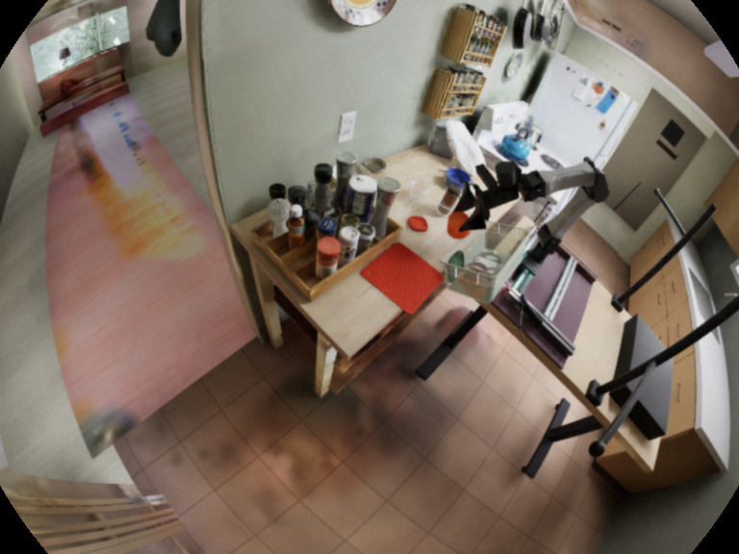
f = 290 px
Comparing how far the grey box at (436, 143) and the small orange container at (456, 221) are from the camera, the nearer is the small orange container.
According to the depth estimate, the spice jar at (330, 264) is 0.701 m from the camera.
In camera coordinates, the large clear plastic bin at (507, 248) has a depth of 1.003 m.
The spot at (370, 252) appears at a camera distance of 0.803 m.
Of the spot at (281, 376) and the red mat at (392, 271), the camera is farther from the spot at (281, 376).
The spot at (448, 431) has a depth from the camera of 1.412 m.
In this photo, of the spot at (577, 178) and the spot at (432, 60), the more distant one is the spot at (432, 60).
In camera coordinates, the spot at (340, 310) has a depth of 0.726 m.
